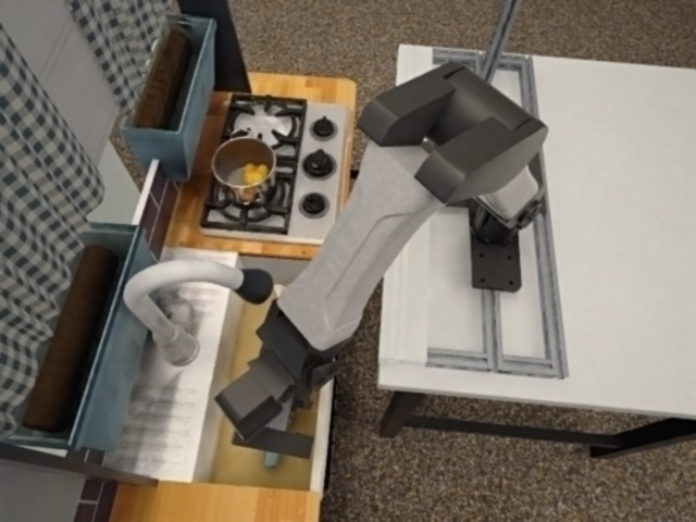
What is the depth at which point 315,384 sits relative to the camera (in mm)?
479

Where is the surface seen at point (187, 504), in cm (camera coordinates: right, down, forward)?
(-19.4, 29.4, 60.4)

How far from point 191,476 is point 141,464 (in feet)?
0.214

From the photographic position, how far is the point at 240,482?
0.704m

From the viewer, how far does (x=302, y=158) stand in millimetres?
836

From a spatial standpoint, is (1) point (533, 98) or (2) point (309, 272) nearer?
(2) point (309, 272)

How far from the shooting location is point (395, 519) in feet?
3.525

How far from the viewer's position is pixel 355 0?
1.867m

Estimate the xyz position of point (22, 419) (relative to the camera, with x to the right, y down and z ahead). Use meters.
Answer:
(-0.343, 0.167, 0.526)

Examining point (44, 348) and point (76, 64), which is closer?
point (76, 64)

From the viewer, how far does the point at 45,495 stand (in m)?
0.456

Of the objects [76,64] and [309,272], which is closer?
[309,272]

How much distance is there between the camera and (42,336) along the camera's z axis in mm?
463

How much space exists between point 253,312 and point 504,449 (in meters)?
0.698

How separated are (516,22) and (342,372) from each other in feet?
4.752

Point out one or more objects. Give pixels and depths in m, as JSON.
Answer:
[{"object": "black burner knob", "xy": [322, 162], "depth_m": 0.806}, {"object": "faucet", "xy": [252, 284], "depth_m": 0.547}, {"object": "dark brown cylinder", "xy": [70, 330], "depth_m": 0.543}, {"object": "metal pot", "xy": [226, 163], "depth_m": 0.767}]

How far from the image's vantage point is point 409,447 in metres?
1.143

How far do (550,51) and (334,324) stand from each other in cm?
172.1
